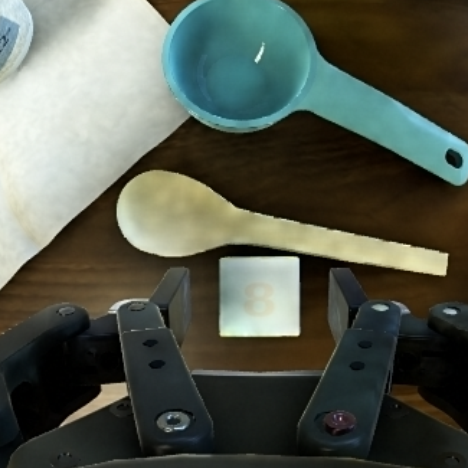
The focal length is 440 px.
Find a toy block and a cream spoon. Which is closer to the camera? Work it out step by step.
Toy block: at (252, 294), depth: about 15.7 cm
Cream spoon: at (144, 212), depth: about 18.7 cm
Comparison: 15.7 < 18.7
Closer to the camera: toy block
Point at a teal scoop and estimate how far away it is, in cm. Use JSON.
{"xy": [209, 58], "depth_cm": 19.7}
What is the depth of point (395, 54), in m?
0.204
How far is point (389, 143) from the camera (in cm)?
17.6
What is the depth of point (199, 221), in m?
0.188
